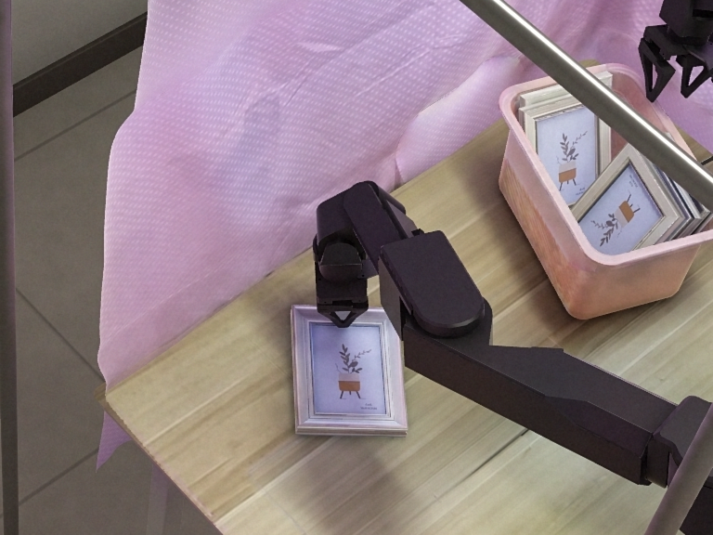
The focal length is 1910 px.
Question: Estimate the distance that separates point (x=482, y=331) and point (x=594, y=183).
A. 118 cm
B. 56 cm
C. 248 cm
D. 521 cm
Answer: B

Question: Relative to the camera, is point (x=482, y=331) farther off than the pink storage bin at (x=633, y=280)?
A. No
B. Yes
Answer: A

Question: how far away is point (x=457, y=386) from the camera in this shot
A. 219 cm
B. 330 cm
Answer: A

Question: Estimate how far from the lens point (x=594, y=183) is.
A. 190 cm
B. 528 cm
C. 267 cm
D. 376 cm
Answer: C

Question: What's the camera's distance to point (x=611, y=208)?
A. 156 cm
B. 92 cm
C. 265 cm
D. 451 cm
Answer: C

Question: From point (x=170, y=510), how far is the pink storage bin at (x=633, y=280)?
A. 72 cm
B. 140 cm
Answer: A

